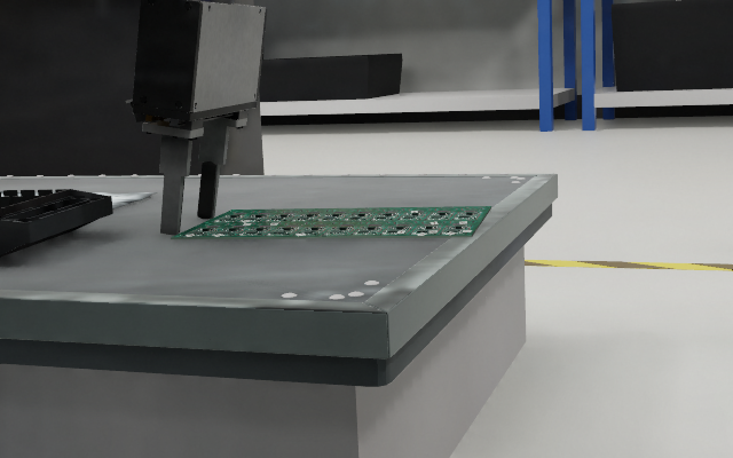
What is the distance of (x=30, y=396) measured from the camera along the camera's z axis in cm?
66.1

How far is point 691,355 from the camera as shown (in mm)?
1012

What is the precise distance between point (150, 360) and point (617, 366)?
526mm

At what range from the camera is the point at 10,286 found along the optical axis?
0.650 m

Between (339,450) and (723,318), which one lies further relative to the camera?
(723,318)

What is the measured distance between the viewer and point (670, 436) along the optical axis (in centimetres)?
80.9

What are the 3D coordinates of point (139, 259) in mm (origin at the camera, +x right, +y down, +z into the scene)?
(-151, 20, 721)

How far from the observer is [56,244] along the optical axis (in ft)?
2.608

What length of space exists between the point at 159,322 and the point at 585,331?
2.057ft

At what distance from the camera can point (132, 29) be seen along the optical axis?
1339 millimetres

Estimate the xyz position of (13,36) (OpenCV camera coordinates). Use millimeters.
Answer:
(-440, -240, 1348)

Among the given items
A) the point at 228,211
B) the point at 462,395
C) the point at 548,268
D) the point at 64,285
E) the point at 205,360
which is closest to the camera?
the point at 205,360

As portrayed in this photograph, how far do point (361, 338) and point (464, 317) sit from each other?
0.957ft

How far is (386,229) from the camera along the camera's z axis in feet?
2.574

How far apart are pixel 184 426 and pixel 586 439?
33.1cm

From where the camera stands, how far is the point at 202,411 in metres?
0.622

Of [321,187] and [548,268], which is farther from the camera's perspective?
[548,268]
